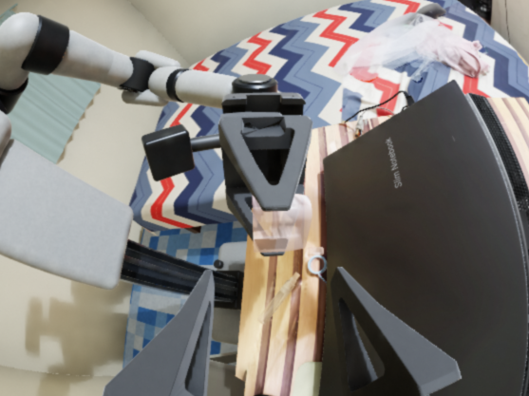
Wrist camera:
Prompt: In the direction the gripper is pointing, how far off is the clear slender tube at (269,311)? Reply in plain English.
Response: 9.0 cm.

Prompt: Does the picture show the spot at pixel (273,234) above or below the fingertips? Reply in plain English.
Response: In the picture, the spot at pixel (273,234) is above the fingertips.

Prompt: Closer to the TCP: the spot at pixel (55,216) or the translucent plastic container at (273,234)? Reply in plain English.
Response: The translucent plastic container — that one's closer.

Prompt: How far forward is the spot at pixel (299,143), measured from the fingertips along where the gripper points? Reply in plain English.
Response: Close to 7.1 cm.

